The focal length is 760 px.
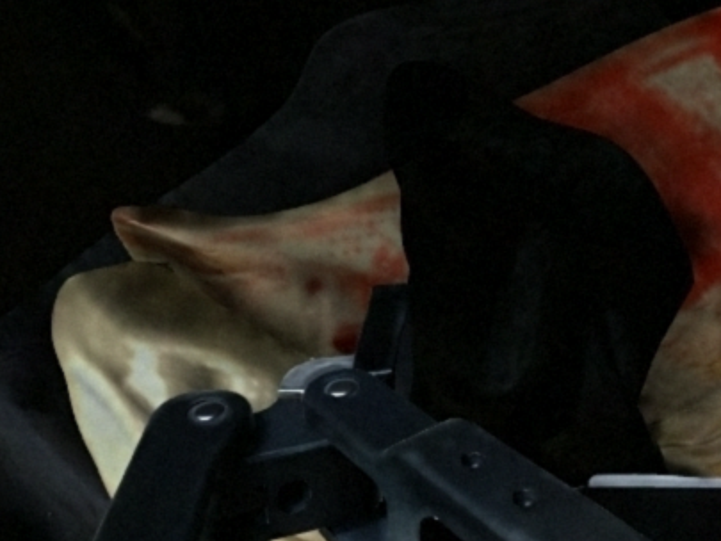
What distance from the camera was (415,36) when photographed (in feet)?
0.69

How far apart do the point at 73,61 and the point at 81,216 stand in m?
0.06

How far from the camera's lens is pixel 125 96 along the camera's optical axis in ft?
0.87

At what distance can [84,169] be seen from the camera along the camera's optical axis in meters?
0.30

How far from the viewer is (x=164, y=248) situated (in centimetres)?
22.4

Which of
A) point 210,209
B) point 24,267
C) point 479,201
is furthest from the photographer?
point 24,267

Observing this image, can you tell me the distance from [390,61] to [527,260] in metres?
0.08

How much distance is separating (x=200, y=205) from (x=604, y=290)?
0.15 m

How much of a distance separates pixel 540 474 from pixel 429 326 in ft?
0.31

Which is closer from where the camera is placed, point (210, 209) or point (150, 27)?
point (150, 27)

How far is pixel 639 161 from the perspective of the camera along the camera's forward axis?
0.18 metres

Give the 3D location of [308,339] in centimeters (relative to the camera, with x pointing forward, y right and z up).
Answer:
(20.6, -1.3, -1.8)

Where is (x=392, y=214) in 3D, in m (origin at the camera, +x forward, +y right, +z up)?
(0.201, 0.009, 0.015)

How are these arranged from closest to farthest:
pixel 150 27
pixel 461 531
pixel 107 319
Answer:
pixel 461 531 → pixel 107 319 → pixel 150 27

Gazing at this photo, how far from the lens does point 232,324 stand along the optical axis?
0.21m

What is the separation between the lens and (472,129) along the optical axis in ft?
0.55

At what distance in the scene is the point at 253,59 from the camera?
0.815 feet

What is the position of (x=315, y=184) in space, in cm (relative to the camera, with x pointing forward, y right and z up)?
(24.2, -1.3, 2.7)

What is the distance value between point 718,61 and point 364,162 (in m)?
0.10

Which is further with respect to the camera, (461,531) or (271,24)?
(271,24)

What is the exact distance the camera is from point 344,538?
0.12 meters

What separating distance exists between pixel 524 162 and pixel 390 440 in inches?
3.23

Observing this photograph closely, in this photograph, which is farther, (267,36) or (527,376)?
(267,36)
